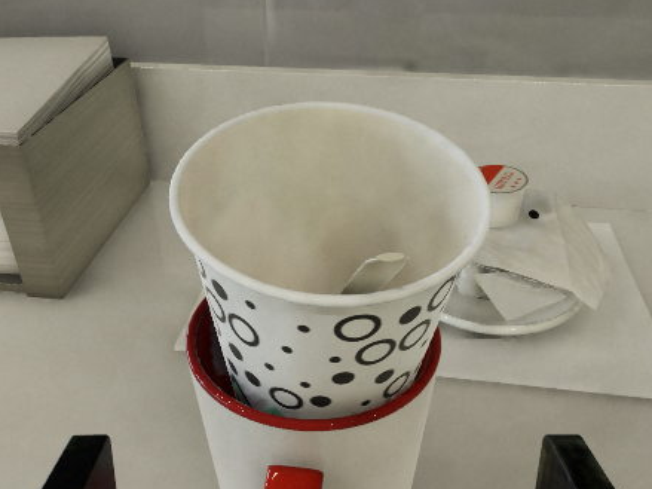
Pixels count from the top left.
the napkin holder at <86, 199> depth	43.8 centimetres
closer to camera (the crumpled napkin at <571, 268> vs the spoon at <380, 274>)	the spoon
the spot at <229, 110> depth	51.2 centimetres
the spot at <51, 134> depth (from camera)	38.8 centimetres
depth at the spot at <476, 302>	40.4 centimetres
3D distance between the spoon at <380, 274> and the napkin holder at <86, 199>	34.8 centimetres
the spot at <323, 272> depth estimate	25.2 centimetres
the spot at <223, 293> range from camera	16.9 centimetres
